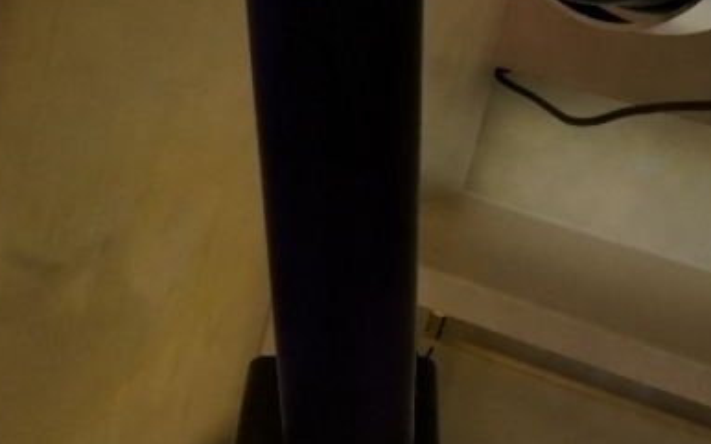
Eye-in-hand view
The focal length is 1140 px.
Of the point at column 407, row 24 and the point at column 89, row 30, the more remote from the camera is the point at column 89, row 30.
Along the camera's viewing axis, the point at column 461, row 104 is 71.3 cm out.
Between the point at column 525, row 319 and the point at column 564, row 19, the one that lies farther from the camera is the point at column 564, row 19.
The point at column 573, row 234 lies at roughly 72.2 cm from the camera.
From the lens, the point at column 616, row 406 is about 74.7 cm away.
